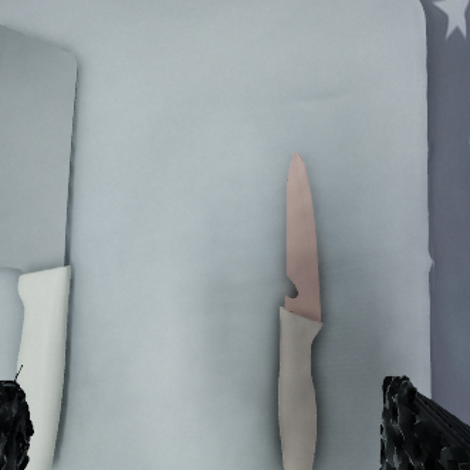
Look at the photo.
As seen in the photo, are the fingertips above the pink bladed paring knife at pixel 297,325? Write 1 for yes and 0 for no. 0.
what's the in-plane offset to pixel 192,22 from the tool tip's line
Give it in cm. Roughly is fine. About 1 cm to the left and 2 cm up.
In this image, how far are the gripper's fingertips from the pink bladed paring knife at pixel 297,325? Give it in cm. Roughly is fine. 28 cm in a straight line.
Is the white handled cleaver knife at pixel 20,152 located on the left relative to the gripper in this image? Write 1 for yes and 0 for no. 1
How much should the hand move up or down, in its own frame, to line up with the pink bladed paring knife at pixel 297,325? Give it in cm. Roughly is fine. The up/down offset of the pink bladed paring knife at pixel 297,325 from the tool axis, in gripper coordinates, is 15 cm down.
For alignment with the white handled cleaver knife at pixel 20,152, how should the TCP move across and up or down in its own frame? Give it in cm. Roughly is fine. Aligning the claw with the white handled cleaver knife at pixel 20,152 in gripper coordinates takes 12 cm to the left and 5 cm down.
